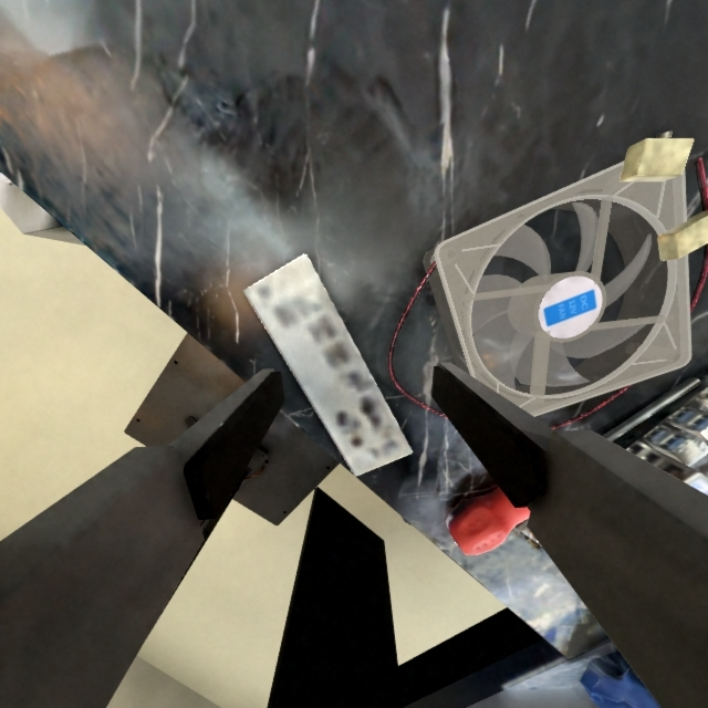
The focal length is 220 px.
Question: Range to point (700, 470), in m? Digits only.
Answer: 0.167

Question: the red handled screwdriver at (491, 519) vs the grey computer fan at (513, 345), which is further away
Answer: red handled screwdriver

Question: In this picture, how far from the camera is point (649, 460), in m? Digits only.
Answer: 0.151

